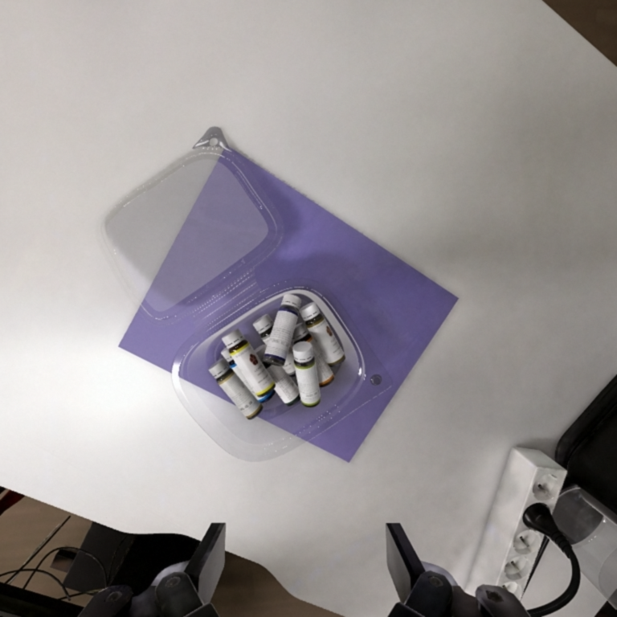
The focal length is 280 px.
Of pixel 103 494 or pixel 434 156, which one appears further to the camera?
pixel 103 494

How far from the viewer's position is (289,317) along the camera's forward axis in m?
0.307

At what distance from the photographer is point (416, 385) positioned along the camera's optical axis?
0.375 metres

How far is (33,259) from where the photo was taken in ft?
1.022

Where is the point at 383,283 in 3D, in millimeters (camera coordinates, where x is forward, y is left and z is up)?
(346, -92, 31)

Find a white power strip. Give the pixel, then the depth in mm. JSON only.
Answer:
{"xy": [508, 553], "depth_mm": 381}

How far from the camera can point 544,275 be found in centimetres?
36.5

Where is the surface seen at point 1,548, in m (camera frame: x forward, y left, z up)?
(1.156, 1.254, -0.978)

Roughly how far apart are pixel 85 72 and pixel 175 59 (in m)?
0.091

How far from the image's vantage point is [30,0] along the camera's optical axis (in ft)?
0.900

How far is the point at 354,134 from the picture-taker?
1.045ft

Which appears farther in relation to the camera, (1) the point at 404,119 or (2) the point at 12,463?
(2) the point at 12,463

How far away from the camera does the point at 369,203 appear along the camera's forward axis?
0.332 metres

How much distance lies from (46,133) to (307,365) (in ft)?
1.190

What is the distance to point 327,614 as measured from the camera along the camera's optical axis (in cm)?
135.0

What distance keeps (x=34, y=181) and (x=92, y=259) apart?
94mm

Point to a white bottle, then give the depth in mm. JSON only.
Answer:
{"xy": [308, 390], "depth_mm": 314}

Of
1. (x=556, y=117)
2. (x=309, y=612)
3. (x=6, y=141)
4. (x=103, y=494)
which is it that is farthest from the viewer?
(x=309, y=612)

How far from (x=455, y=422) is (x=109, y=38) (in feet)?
1.955
